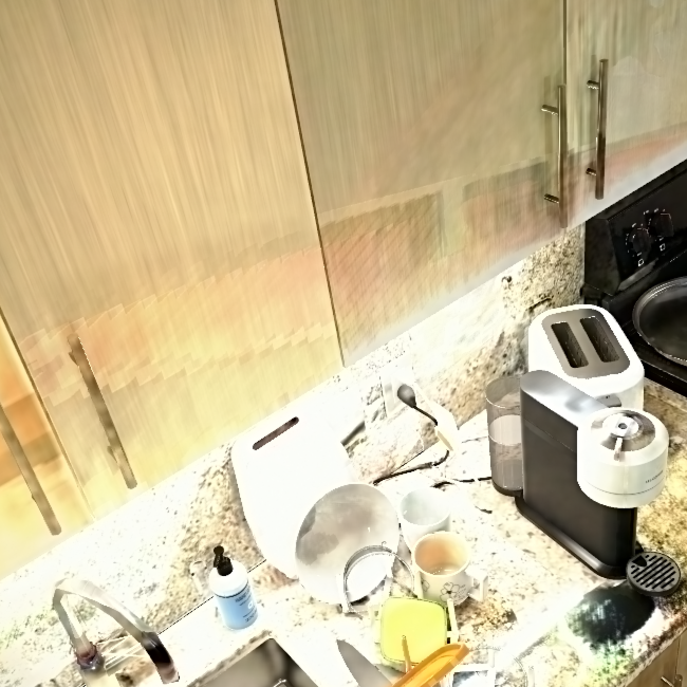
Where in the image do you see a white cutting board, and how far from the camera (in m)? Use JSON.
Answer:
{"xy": [274, 511], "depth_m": 1.614}

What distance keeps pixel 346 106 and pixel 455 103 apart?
0.563 feet

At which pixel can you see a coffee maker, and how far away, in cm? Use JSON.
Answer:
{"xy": [617, 469], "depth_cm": 140.0}

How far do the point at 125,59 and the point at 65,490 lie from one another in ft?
1.504

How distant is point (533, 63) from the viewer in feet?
3.949

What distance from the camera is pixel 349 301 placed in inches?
45.82

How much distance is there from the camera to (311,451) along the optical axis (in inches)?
64.55

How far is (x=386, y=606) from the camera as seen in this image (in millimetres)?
1533

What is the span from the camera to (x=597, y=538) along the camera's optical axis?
1.572 meters

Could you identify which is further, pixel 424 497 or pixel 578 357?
pixel 578 357

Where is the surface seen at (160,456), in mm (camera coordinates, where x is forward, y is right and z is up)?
(1068, -213, -131)

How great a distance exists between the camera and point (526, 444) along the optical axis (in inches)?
64.20

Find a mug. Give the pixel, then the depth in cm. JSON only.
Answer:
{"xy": [439, 568], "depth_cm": 164.6}

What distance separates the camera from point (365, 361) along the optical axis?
1689mm

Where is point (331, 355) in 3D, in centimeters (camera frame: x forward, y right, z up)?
(118.2, -1.6, -1.6)

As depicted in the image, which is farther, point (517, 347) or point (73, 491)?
point (517, 347)

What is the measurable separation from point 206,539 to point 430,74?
902 millimetres

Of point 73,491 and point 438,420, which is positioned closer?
point 73,491

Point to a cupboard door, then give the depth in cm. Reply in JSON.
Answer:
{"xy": [465, 143], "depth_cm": 118.3}

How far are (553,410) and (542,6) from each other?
636 mm

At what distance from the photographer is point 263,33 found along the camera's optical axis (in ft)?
3.075
